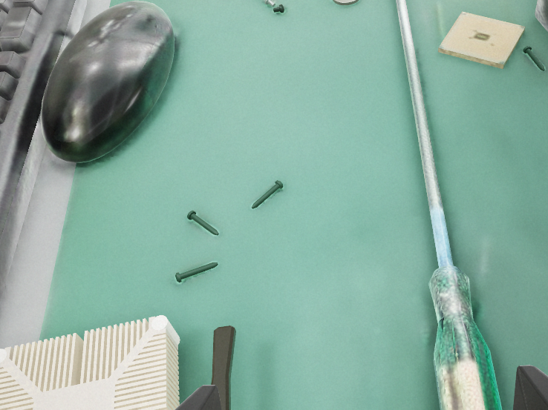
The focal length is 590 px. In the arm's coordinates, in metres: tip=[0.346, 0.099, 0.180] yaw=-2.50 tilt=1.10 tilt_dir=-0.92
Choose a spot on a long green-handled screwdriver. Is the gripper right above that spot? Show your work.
Long green-handled screwdriver: pixel (477, 385)
Where the gripper would land: below the image
Gap right in the image ≈ 0.037 m
Gap up in the image ≈ 0.039 m
Image right, in the arm's axes = (cos(yaw), sin(yaw)) = (cos(-2.50), sin(-2.50)) = (-0.801, -0.598)
Image up, in the arm's axes = (-sin(yaw), cos(yaw)) = (0.598, -0.801)
Move = gap right · image right + gap up · image up = 0.037 · (-0.801, -0.598) + 0.039 · (0.598, -0.801) = (-0.006, -0.053) m
New position = tip + move = (0.346, 0.099) + (-0.006, -0.053) = (0.340, 0.046) m
Distance to move = √((-0.006)² + (-0.053)²) = 0.053 m
Lined up (within 0.02 m)? 0.053 ≥ 0.02, so no
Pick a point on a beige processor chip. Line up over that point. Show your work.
Beige processor chip: pixel (477, 39)
Where the gripper would land: below the image
Gap right in the image ≈ 0.069 m
Gap up in the image ≈ 0.257 m
Image right, in the arm's axes = (cos(yaw), sin(yaw)) = (cos(-2.50), sin(-2.50)) = (-0.801, -0.598)
Image up, in the arm's axes = (-sin(yaw), cos(yaw)) = (0.598, -0.801)
Move = gap right · image right + gap up · image up = 0.069 · (-0.801, -0.598) + 0.257 · (0.598, -0.801) = (0.098, -0.247) m
New position = tip + move = (0.346, 0.099) + (0.098, -0.247) = (0.444, -0.148) m
Distance to move = √(0.098² + (-0.247)²) = 0.266 m
Lined up already (within 0.02 m)? 0.266 ≥ 0.02, so no
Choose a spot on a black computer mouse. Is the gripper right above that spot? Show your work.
Black computer mouse: pixel (122, 67)
Where the gripper would land: below the image
Gap right in the image ≈ -0.136 m
Gap up in the image ≈ 0.223 m
Image right, in the arm's axes = (cos(yaw), sin(yaw)) = (cos(-2.50), sin(-2.50)) = (-0.801, -0.598)
Image up, in the arm's axes = (-sin(yaw), cos(yaw)) = (0.598, -0.801)
Move = gap right · image right + gap up · image up = -0.136 · (-0.801, -0.598) + 0.223 · (0.598, -0.801) = (0.242, -0.097) m
New position = tip + move = (0.346, 0.099) + (0.242, -0.097) = (0.588, 0.002) m
Distance to move = √(0.242² + (-0.097)²) = 0.261 m
Lined up (within 0.02 m)? 0.261 ≥ 0.02, so no
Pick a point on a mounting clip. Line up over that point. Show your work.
Mounting clip: pixel (220, 348)
Where the gripper would land: below the image
Gap right in the image ≈ -0.056 m
Gap up in the image ≈ 0.050 m
Image right, in the arm's axes = (cos(yaw), sin(yaw)) = (cos(-2.50), sin(-2.50)) = (-0.801, -0.598)
Image up, in the arm's axes = (-sin(yaw), cos(yaw)) = (0.598, -0.801)
Move = gap right · image right + gap up · image up = -0.056 · (-0.801, -0.598) + 0.050 · (0.598, -0.801) = (0.075, -0.007) m
New position = tip + move = (0.346, 0.099) + (0.075, -0.007) = (0.421, 0.092) m
Distance to move = √(0.075² + (-0.007)²) = 0.075 m
Lined up already (within 0.02 m)? 0.075 ≥ 0.02, so no
